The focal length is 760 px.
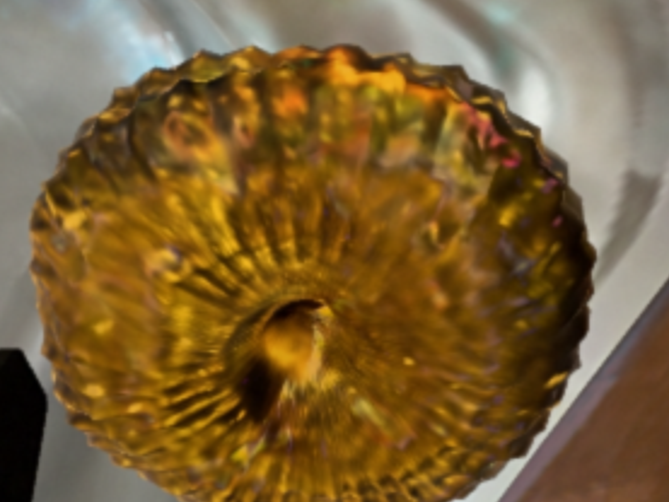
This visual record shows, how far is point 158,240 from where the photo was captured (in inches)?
4.01

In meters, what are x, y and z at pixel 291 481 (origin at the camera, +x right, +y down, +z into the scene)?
(-0.007, 0.038, 0.127)

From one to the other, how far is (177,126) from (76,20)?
18.5cm

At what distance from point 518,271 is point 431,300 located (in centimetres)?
1.3

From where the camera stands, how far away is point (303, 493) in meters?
0.130

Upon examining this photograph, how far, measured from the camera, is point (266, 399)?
0.122 metres

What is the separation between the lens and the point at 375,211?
101 millimetres

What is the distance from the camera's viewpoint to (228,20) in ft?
0.420

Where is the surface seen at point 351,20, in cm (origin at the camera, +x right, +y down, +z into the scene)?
(0.3, -3.9, 12.9)

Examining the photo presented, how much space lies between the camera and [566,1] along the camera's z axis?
131mm

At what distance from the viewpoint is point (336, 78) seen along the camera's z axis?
0.095m

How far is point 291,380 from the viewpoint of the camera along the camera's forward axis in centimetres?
12.3
